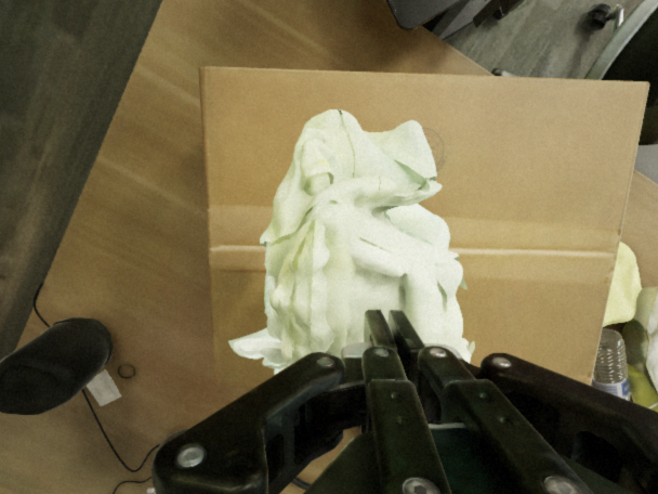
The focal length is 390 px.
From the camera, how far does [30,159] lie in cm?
131.6

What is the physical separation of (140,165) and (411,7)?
48.1 cm

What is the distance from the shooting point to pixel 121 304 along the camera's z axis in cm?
70.0

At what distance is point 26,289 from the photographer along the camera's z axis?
1401 millimetres

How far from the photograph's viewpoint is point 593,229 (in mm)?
428

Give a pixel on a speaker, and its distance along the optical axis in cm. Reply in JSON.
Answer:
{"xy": [47, 385], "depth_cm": 54.8}

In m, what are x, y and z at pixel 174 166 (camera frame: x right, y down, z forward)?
(-0.259, -0.135, 0.656)

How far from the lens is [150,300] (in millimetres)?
700

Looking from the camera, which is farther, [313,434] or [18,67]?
[18,67]

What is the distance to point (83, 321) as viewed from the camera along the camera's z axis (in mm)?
671

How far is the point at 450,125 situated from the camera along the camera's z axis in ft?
1.323

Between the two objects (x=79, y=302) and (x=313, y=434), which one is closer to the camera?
(x=313, y=434)

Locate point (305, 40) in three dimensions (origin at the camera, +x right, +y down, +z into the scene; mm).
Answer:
(-36, -325, 625)

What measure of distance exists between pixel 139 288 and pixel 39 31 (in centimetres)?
108.7

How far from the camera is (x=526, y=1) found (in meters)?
1.266

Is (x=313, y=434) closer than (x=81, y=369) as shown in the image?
Yes

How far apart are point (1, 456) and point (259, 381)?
2.273 feet

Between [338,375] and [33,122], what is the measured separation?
1.600 m
